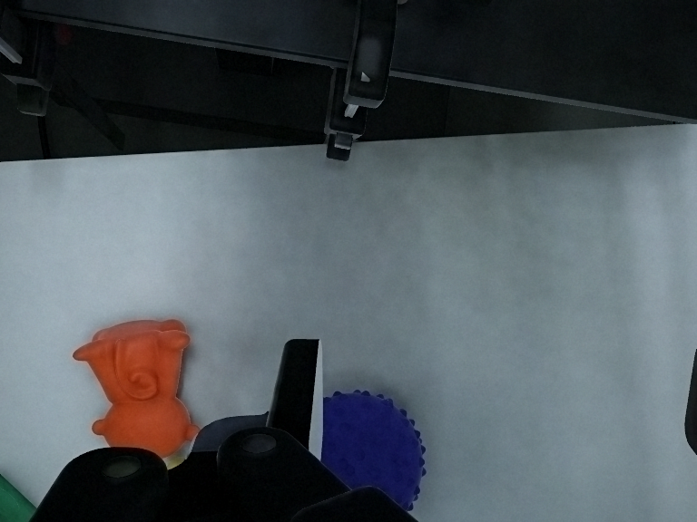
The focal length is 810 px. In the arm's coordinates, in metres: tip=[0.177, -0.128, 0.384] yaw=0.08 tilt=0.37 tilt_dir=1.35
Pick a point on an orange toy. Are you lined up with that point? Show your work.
Orange toy: pixel (134, 393)
Spot straight below the gripper: (338, 306)
Gap right in the picture ≈ -0.122 m
Gap up in the picture ≈ -0.049 m
Picture right, in the arm's axes = (cos(yaw), sin(yaw)) = (cos(0.08), sin(0.08)) = (0.997, 0.080)
Picture up, in the arm's axes = (-sin(yaw), cos(yaw)) = (-0.080, 0.997)
Move = gap right * picture right + gap up * picture up = -0.122 * (0.997, 0.080) + (-0.049) * (-0.080, 0.997) = (-0.118, -0.059) m
Goal = tip + move = (0.177, -0.128) + (-0.118, -0.059) = (0.059, -0.187) m
Length of the move = sqrt((-0.118)^2 + (-0.059)^2) = 0.132 m
Lined up (within 0.02 m)? 0.132 >= 0.02, so no
